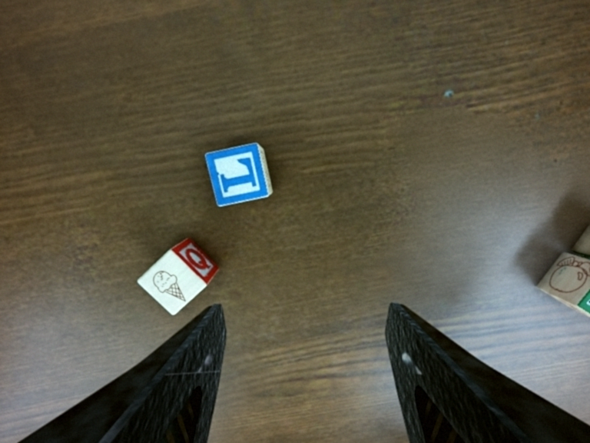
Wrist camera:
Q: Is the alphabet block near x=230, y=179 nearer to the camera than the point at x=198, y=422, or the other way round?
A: Closer: the point at x=198, y=422
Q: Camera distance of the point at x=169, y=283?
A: About 16.9 cm.
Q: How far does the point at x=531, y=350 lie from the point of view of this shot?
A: I'd estimate 21.3 cm.
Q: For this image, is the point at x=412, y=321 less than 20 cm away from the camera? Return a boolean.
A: True
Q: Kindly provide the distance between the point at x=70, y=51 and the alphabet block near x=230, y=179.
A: Estimated: 13.0 cm.
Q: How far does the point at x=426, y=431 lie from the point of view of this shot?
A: Close to 7.2 cm.
